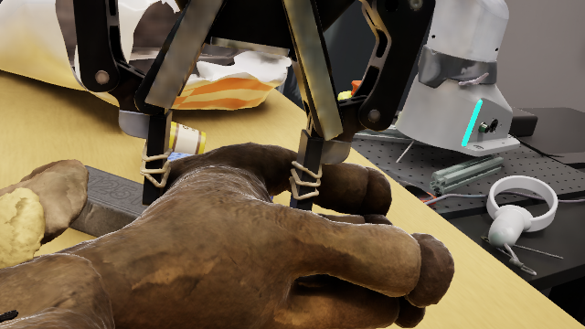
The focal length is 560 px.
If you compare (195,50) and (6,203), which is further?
(195,50)

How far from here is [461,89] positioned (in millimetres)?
864

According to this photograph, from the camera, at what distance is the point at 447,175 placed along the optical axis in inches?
32.56

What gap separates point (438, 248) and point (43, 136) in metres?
0.48

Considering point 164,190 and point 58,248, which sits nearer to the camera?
point 164,190

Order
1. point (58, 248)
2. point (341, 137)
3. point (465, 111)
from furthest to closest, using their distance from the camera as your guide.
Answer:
point (465, 111), point (58, 248), point (341, 137)

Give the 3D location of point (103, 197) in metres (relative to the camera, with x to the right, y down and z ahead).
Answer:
(-0.140, 0.025, 0.417)

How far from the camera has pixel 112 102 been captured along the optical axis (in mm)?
581

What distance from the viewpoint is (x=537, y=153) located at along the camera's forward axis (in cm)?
111.2

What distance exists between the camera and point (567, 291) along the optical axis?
1.48 meters

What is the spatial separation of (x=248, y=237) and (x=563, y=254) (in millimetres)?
664

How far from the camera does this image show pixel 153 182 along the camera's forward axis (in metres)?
0.23

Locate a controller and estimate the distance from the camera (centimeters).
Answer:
(505,215), 74.0 centimeters

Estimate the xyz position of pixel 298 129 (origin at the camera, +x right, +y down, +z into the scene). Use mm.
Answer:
(8, -47, 755)

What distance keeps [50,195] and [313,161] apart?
102mm

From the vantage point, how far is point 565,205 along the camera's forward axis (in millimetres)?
907

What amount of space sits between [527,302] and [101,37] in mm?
388

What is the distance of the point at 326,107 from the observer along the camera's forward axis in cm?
21.8
